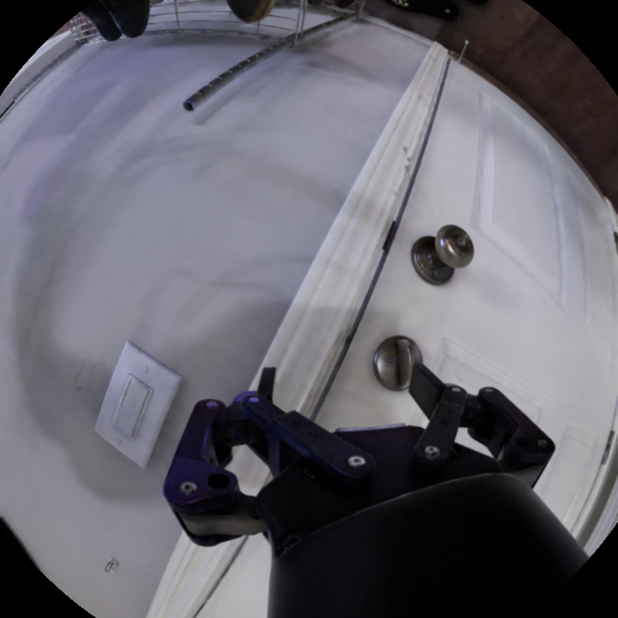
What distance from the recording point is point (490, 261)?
0.320 m

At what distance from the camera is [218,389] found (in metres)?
0.240

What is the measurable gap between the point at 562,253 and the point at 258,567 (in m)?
0.793

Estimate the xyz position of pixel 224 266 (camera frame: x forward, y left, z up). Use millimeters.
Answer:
(263, 90, 45)

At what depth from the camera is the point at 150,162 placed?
0.279m

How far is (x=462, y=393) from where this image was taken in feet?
0.358

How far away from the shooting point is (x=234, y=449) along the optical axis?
22.0cm

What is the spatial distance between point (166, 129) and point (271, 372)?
40.5 centimetres

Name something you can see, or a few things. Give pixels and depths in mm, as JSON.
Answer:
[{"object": "shoe rack", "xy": [203, 96], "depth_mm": 260}, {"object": "light switch rocker", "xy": [125, 410], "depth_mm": 213}]

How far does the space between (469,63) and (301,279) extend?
40.68 inches

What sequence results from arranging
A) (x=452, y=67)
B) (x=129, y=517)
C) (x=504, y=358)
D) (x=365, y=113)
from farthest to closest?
(x=452, y=67) → (x=365, y=113) → (x=504, y=358) → (x=129, y=517)

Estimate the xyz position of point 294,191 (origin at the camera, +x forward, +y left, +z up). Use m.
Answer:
(0.289, 0.018, 0.142)

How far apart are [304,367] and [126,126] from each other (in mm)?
484

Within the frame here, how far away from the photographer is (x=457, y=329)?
293mm

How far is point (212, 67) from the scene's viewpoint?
1.091 feet

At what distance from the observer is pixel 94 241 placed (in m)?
0.250

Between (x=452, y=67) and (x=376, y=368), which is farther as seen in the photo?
(x=452, y=67)

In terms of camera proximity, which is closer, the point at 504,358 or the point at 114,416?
the point at 114,416
